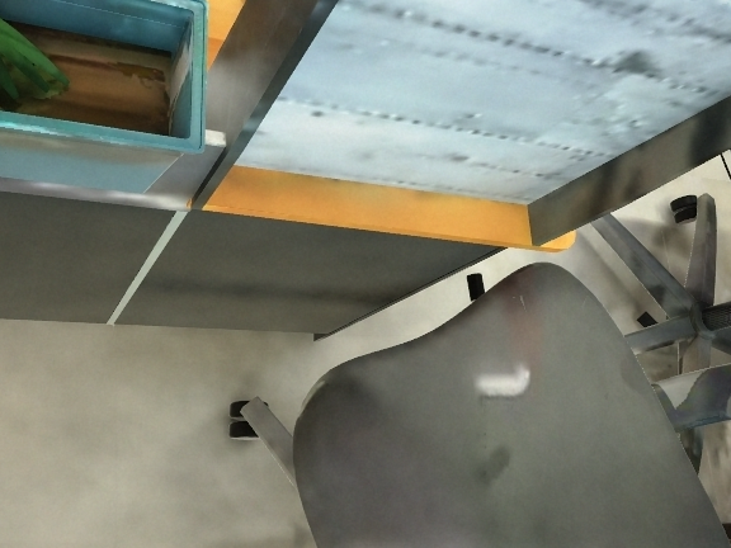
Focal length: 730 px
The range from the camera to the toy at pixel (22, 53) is 39.5 cm.
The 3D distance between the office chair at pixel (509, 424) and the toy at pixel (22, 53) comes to 57.9 cm.
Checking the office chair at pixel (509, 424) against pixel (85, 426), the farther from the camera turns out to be pixel (85, 426).
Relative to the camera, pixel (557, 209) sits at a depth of 69.3 cm.
